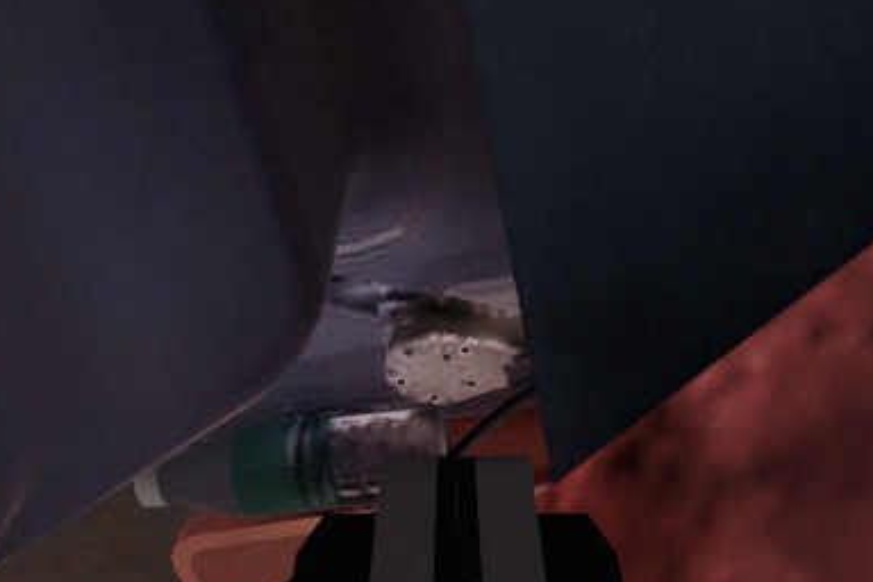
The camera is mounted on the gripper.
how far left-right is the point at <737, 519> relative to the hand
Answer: 27 mm to the right.
